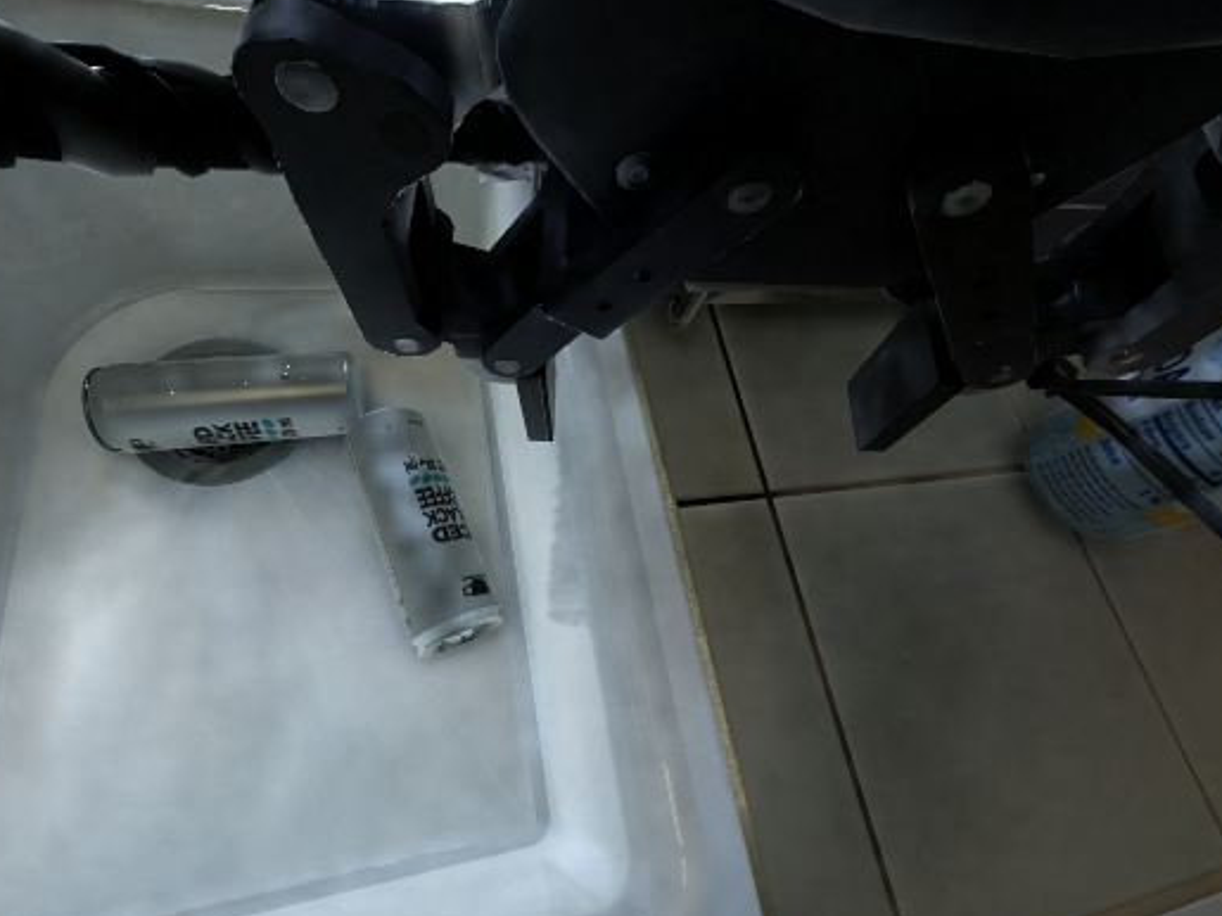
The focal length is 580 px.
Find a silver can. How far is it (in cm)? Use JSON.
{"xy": [442, 615], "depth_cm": 33.5}
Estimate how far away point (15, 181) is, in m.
0.332
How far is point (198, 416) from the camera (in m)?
0.365
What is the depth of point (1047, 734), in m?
0.232
